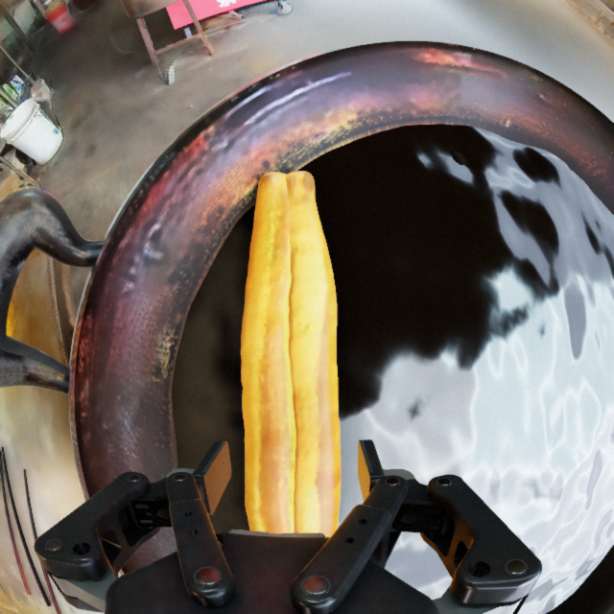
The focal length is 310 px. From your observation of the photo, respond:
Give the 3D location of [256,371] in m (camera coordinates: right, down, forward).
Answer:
(-0.029, 0.037, 0.173)

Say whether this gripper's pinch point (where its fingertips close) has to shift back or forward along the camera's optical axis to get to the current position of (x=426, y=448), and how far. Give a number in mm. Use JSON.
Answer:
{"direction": "forward", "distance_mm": 31}

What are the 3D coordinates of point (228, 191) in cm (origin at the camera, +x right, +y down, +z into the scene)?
(-5.6, -8.3, 20.7)

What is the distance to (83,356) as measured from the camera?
0.150 metres

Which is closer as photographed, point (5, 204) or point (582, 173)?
point (5, 204)

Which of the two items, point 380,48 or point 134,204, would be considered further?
point 380,48

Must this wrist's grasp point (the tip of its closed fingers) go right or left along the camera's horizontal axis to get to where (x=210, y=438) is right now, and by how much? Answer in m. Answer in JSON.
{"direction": "left", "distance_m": 0.058}

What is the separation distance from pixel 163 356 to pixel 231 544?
0.493 ft

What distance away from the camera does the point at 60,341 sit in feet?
0.873

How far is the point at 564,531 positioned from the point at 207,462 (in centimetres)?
31.0

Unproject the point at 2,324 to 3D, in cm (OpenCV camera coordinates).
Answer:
(-16.9, 1.0, 11.2)

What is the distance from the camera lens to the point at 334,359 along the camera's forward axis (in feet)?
0.606

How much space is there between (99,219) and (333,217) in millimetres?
1428

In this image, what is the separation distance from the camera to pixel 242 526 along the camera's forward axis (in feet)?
0.584

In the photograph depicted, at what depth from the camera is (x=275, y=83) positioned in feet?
0.596

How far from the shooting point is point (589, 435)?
0.173m

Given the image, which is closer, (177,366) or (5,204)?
(5,204)

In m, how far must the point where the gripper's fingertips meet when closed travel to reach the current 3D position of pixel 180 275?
0.136

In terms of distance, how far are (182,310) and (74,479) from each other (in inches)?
10.02

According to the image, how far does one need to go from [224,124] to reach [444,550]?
258 millimetres

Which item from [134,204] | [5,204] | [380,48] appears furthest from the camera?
[380,48]

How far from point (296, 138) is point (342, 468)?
240mm

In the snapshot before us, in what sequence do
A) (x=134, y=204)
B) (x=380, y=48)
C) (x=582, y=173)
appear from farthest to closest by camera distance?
(x=582, y=173)
(x=380, y=48)
(x=134, y=204)

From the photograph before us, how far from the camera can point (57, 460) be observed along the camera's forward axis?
0.240 metres

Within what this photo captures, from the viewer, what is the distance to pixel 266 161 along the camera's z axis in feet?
0.697

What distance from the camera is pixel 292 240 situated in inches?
7.53

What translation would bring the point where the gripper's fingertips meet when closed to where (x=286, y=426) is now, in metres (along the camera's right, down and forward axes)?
(-0.005, -0.009, 0.017)
